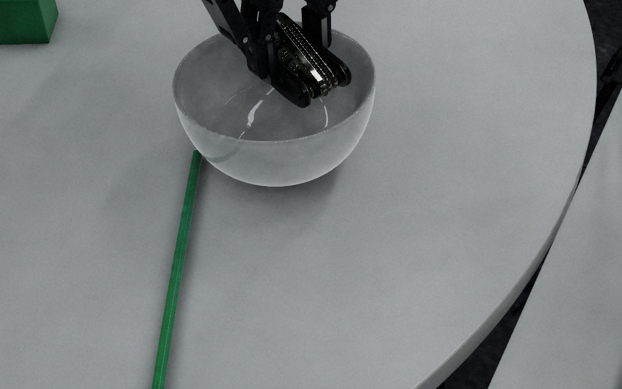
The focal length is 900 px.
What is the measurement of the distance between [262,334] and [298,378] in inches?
1.69

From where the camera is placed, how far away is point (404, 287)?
0.627 metres

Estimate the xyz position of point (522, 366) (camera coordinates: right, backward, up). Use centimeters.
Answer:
(13.8, -58.3, -11.1)

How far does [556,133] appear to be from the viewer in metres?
0.738

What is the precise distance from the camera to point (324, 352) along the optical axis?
0.590 meters

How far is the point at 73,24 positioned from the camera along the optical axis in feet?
2.840

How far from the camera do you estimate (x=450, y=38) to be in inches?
32.90

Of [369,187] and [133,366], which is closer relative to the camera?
[133,366]

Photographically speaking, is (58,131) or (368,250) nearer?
(368,250)

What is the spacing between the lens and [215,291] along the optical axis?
2.061 feet

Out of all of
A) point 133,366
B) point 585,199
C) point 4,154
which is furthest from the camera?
point 4,154

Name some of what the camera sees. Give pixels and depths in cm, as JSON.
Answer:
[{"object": "green stick", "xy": [178, 264], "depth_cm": 63.6}, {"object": "black multitool", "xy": [297, 61], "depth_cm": 63.8}]

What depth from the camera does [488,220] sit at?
670mm

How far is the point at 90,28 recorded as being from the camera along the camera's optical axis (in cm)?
86.0

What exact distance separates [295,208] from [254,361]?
0.463 ft

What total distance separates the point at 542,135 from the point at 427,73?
12.2 centimetres

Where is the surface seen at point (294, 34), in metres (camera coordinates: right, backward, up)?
(-0.012, -0.646, 0.115)

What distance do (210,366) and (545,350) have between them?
220 millimetres
